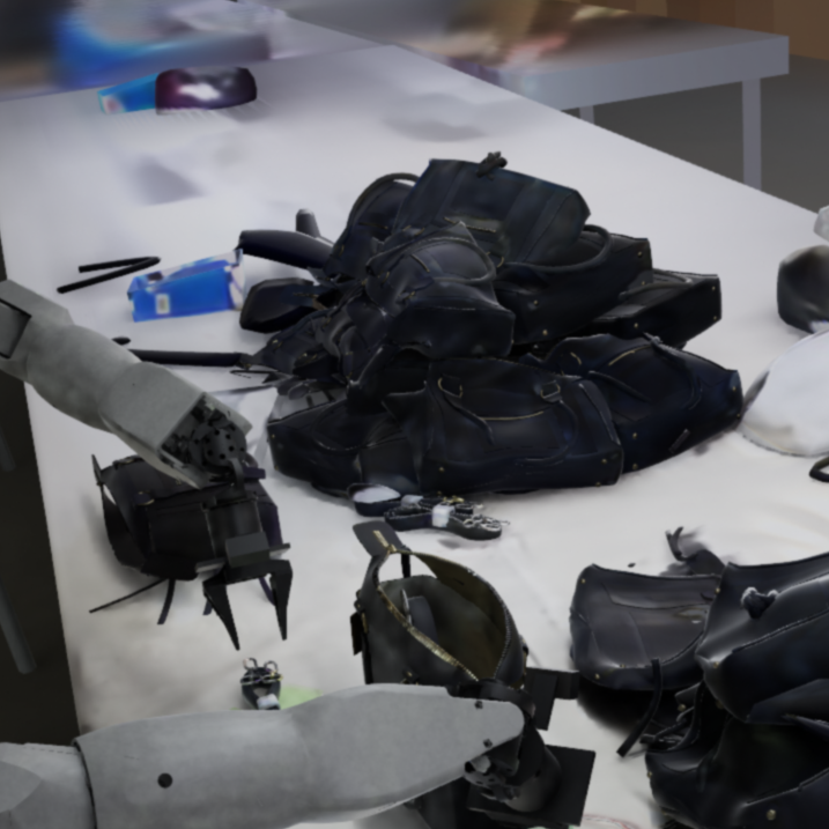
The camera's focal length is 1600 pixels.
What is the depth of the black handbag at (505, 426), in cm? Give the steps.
Actual span ~ 30.5 cm
Edges: (402, 429), (612, 423)
Apparent span = sqrt((612 - 402)**2 + (429 - 423)**2) = 210 px
Distance = focal length * actual span / apparent span = 1600 * 30.5 / 210 = 232.4 cm
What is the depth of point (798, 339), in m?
2.851
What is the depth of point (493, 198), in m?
2.613
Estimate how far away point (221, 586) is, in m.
1.719
